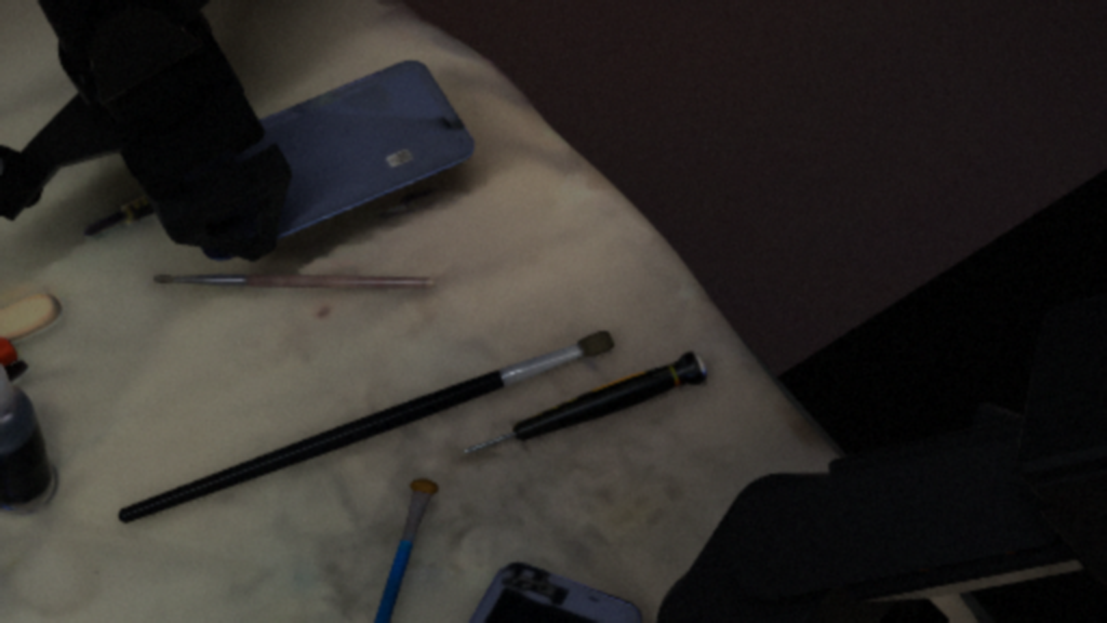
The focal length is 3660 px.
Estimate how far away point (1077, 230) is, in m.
2.535
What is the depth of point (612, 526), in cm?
182.0
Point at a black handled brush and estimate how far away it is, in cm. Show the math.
Position in the image: (589, 349)
Edges: (119, 517), (611, 338)
Span in the image = √((611 − 119)² + (517 − 338)²) = 524 px
Physical span ≈ 26.7 cm
Depth = focal length × physical span ÷ span in the image = 3660 × 26.7 ÷ 524 = 186.5 cm
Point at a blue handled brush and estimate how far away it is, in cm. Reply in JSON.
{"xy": [418, 509], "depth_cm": 182.5}
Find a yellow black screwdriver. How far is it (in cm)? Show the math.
Position in the image: (608, 396)
Edges: (512, 430), (704, 364)
Span in the image = √((704 − 512)² + (430 − 364)²) = 203 px
Physical span ≈ 10.3 cm
Depth = focal length × physical span ÷ span in the image = 3660 × 10.3 ÷ 203 = 185.7 cm
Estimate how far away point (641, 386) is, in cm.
185.2
